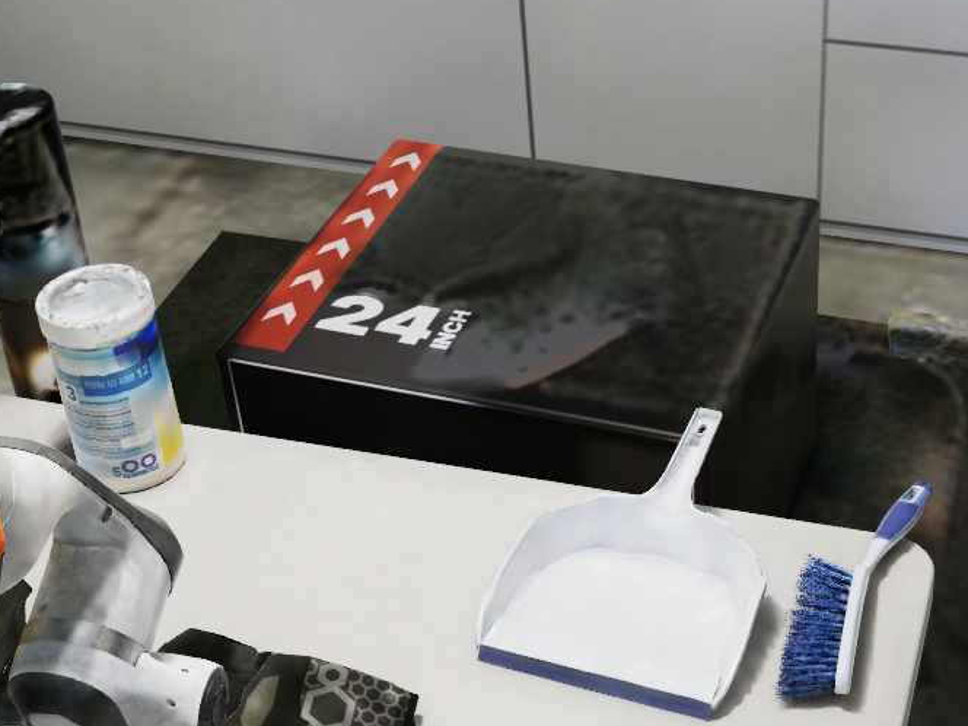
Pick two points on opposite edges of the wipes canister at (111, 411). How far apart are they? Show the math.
True size ~ 10.7 cm
Endpoints: (67, 422), (174, 396)
Size in pixels = sqrt((174 - 67)**2 + (422 - 396)**2) = 110 px
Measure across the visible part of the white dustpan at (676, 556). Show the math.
True size ~ 23.6 cm
Endpoints: (532, 519), (766, 580)
Size in pixels = sqrt((766 - 532)**2 + (580 - 519)**2) = 242 px
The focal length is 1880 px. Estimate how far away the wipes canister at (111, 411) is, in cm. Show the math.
Distance from the camera = focal length * true size / size in pixels = 1880 * 10.7 / 110 = 182.9 cm
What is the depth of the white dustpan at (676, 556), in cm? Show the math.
Distance from the camera = focal length * true size / size in pixels = 1880 * 23.6 / 242 = 183.3 cm
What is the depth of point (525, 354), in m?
2.694
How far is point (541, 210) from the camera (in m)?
3.008
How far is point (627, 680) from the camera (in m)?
1.676
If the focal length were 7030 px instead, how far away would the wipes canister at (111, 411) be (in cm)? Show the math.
Distance from the camera = focal length * true size / size in pixels = 7030 * 10.7 / 110 = 683.8 cm
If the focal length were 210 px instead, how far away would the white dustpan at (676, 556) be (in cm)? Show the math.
Distance from the camera = focal length * true size / size in pixels = 210 * 23.6 / 242 = 20.5 cm
